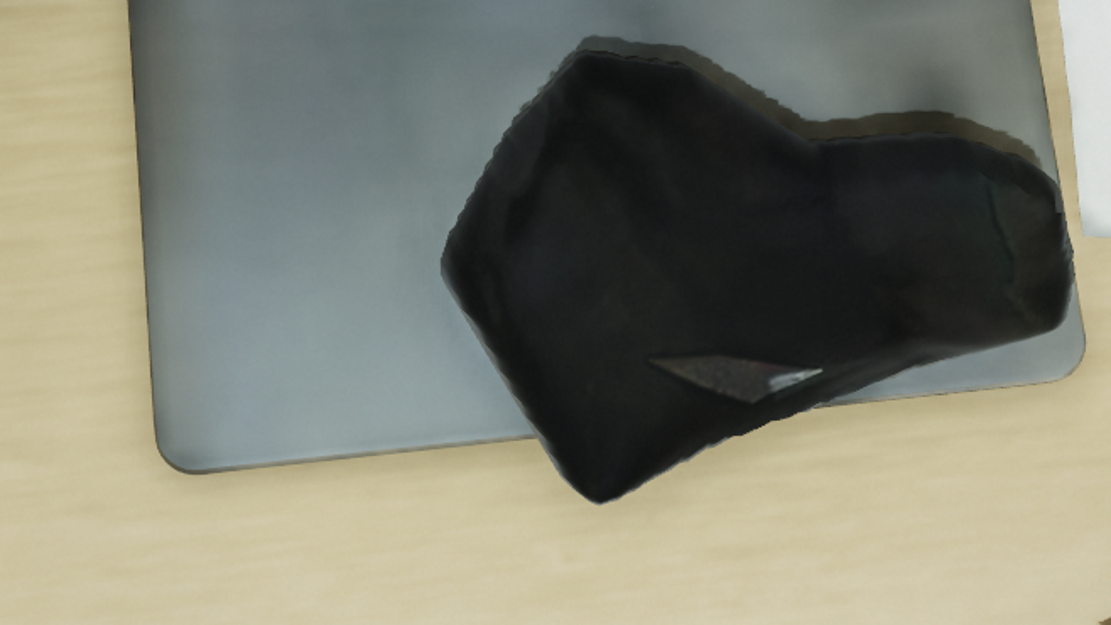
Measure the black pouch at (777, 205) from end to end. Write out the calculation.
Actual size ≈ 13.5 cm
Endpoints: (469, 325), (958, 135)
Size in the image = √((958 − 469)² + (325 − 135)²) = 525 px
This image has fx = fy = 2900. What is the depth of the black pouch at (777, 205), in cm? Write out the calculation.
Distance from the camera = focal length × actual size ÷ size in the image = 2900 × 13.5 ÷ 525 = 74.6 cm
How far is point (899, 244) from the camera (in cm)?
72.6
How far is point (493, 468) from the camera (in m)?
0.78
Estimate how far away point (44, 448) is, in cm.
77.7
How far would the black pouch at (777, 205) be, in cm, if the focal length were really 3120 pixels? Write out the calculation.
Distance from the camera = focal length × actual size ÷ size in the image = 3120 × 13.5 ÷ 525 = 80.2 cm
